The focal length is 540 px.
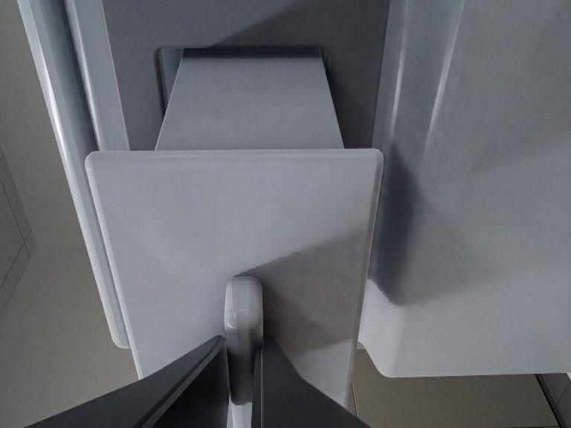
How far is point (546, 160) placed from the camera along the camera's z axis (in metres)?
0.140

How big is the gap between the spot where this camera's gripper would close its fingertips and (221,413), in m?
0.017

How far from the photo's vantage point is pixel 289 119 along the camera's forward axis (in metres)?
0.111

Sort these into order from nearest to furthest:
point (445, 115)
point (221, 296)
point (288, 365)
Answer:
point (288, 365), point (221, 296), point (445, 115)

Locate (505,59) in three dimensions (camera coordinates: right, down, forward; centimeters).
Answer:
(5.0, -3.5, 12.2)

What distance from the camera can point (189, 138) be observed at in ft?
0.340

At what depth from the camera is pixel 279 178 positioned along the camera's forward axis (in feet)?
0.294

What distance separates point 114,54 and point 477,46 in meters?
0.086

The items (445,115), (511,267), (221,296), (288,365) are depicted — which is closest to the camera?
(288,365)

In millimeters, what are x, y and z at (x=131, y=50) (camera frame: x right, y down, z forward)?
(-38, -40, 133)

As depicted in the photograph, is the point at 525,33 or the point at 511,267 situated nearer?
the point at 525,33

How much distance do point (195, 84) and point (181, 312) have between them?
2.04 inches

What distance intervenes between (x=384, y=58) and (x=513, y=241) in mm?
65

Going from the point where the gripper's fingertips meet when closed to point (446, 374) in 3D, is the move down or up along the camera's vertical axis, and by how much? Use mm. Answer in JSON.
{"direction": "down", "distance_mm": 29}

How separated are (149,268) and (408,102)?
0.081 m

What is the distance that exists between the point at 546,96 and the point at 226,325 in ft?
0.305

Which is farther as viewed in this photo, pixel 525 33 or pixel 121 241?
pixel 525 33

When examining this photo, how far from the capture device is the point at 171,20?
129 mm

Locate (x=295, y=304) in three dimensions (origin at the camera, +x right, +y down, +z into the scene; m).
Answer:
(0.002, 0.018, 0.108)

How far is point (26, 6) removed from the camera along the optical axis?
126mm

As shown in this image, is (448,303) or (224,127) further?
(448,303)

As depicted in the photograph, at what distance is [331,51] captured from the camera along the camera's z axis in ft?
0.443

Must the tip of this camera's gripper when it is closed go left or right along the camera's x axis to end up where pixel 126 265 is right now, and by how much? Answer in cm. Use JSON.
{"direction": "left", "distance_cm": 2.0}

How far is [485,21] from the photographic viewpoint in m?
0.117

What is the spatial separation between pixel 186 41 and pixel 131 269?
6.1 cm

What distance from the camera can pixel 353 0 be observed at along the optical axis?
0.127 m

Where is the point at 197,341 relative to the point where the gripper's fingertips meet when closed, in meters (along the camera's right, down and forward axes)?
(-0.010, -0.002, 0.000)
